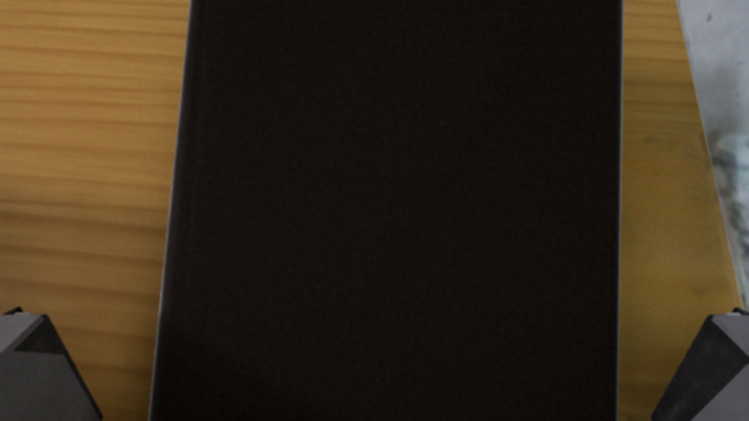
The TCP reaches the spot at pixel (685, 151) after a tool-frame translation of 91 millimetres to the right, 16 millimetres up and 42 millimetres forward.
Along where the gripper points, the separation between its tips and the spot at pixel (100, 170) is 36 millimetres.
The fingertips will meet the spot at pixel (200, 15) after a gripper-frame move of 32 millimetres to the left, 52 millimetres up and 13 millimetres forward.
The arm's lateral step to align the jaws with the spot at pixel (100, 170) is 79 millimetres to the left.
